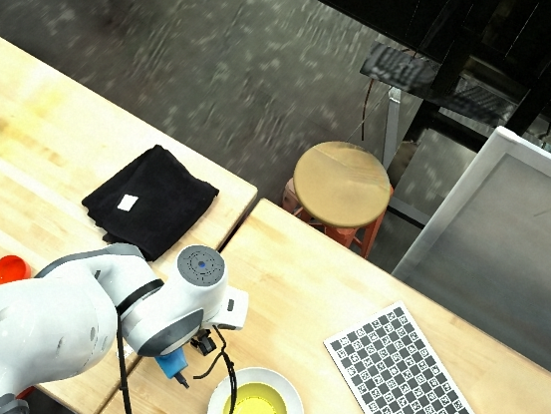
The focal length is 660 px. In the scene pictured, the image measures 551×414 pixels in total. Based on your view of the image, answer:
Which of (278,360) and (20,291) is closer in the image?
(20,291)

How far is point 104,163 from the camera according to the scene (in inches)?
58.24

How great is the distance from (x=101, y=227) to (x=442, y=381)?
2.562ft

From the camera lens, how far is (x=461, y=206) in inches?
53.66

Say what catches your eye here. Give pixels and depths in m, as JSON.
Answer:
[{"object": "black folded cloth", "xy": [152, 205], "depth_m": 1.390}]

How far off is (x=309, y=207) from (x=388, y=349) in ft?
1.760

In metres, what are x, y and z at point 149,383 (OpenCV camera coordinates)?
(-0.240, 0.337, 1.262)

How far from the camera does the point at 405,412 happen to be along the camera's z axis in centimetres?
129.1

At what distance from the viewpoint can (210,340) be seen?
1.163 m

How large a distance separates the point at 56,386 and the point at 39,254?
0.275m

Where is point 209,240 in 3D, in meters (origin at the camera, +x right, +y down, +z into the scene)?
(-0.142, 0.073, 1.422)

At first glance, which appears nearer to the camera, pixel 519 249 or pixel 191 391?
pixel 191 391

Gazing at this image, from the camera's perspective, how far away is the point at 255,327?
1.342 m

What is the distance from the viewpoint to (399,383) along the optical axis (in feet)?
4.322

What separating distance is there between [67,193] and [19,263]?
188 mm

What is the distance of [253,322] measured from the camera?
4.418 ft

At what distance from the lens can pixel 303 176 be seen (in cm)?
182.0

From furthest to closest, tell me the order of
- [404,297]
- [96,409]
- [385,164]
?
[385,164]
[404,297]
[96,409]
